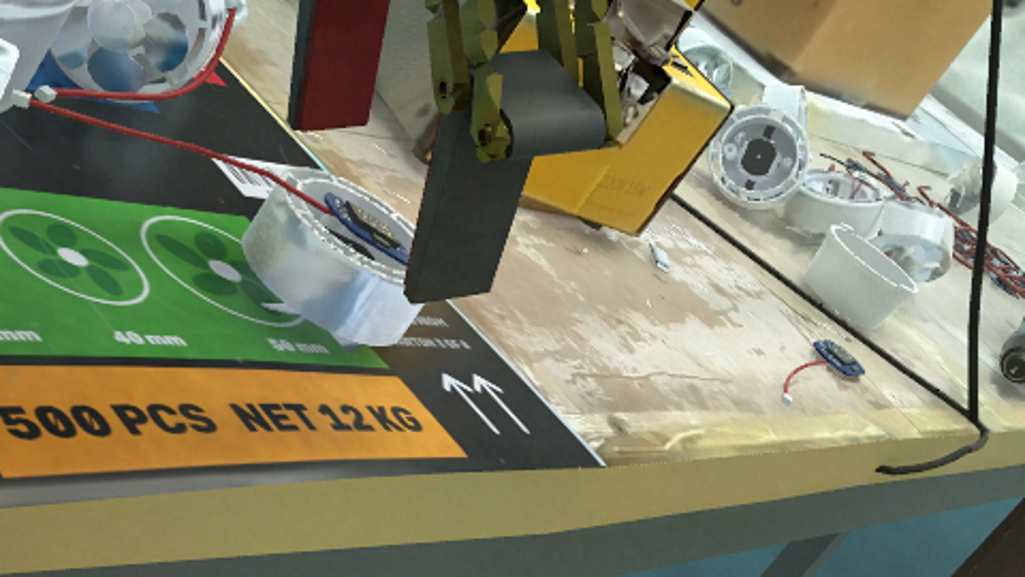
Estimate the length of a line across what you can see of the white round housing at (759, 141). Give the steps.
True size ≈ 5.7 cm
Edge pixels: (759, 104), (759, 209)
Size in pixels = 209 - 104 = 105 px
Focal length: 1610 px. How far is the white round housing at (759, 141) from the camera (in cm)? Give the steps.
Distance = focal length · true size / size in pixels = 1610 · 5.7 / 105 = 87.4 cm
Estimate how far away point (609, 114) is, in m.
0.36
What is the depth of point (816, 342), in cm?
73.0
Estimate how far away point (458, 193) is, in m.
0.38
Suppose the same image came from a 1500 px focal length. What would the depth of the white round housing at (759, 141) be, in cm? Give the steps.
Distance = focal length · true size / size in pixels = 1500 · 5.7 / 105 = 81.4 cm
